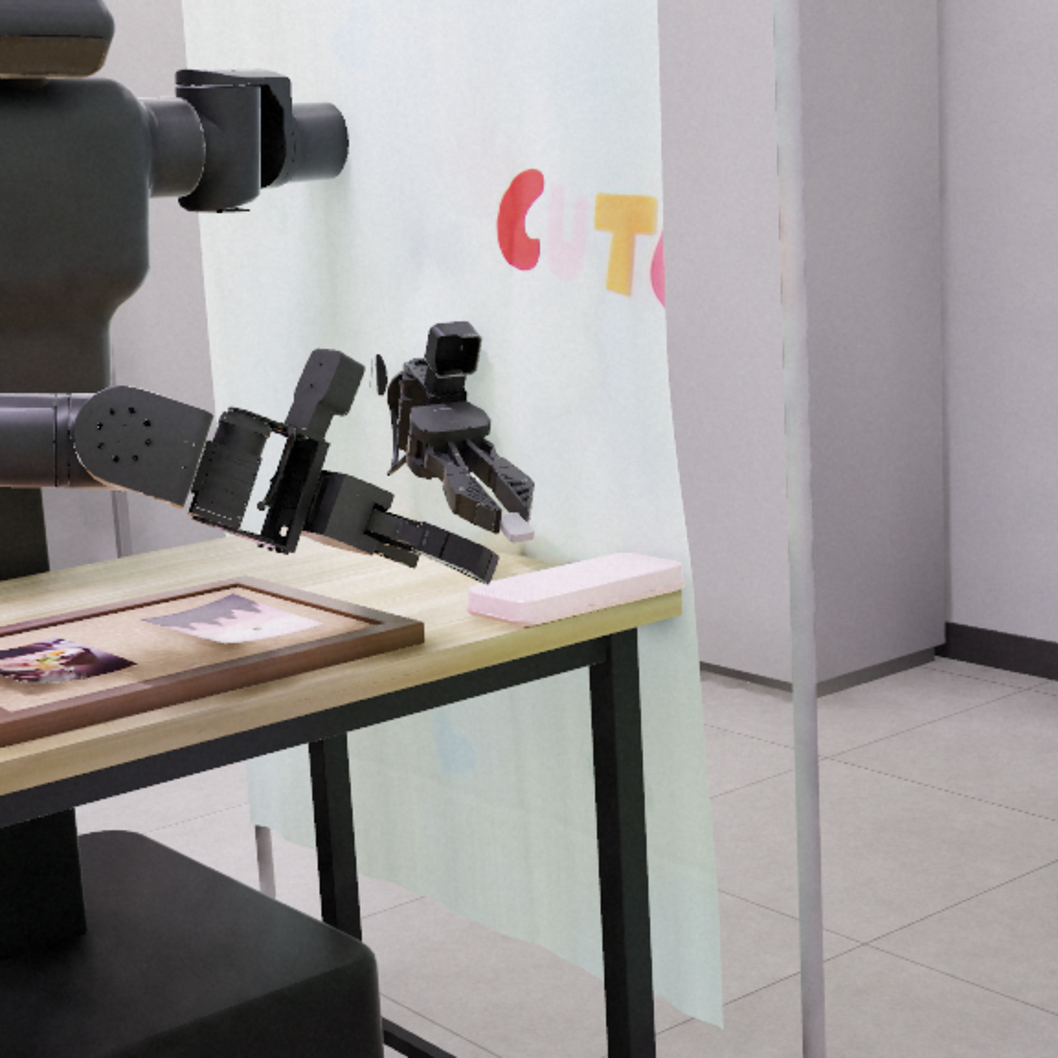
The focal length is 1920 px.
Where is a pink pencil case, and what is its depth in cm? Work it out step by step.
Location: (500, 599)
Edge pixels: (468, 613), (681, 565)
Apparent size = √((681 − 468)² + (613 − 565)²) = 218 px
True size ≈ 20.7 cm
Distance = focal length × true size ÷ apparent size = 1920 × 20.7 ÷ 218 = 182.3 cm
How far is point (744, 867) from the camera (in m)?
3.064
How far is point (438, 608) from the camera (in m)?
1.764
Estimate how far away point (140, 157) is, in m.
1.853
